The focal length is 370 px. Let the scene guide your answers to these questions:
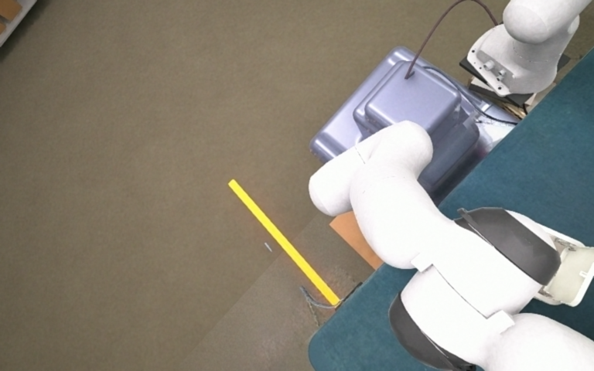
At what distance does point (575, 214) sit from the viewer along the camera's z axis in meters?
0.89

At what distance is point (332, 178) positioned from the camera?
27.56 inches

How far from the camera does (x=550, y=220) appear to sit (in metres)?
0.91

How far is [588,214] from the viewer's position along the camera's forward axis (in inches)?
34.85

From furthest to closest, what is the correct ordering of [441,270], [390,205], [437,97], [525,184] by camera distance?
[437,97], [525,184], [390,205], [441,270]

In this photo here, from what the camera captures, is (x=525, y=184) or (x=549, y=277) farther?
(x=525, y=184)

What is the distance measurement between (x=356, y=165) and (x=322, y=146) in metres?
0.83

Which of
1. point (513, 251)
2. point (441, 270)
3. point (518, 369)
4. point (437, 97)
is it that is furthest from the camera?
point (437, 97)

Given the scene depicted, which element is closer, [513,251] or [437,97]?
[513,251]

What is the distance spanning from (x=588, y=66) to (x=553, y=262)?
32.69 inches

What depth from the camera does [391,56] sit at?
1.51m

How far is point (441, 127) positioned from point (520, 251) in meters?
0.74

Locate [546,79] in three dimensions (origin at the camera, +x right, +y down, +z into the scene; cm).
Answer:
(62.9, -26.6, 93.6)

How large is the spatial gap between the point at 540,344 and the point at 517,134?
2.501 feet

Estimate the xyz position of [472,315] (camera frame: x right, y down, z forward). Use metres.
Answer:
(0.194, 0.143, 0.409)

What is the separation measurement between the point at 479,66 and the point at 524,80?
5.38 inches

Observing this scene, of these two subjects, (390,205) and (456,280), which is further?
(390,205)

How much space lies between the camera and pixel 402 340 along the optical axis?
1.483 feet

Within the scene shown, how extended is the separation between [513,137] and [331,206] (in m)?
0.59

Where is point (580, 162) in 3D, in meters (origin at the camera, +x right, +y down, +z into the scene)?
(0.697, -0.056, 0.913)

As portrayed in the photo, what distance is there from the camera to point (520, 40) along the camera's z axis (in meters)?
0.71

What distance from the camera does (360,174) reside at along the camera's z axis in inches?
23.52

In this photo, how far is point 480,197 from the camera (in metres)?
0.97
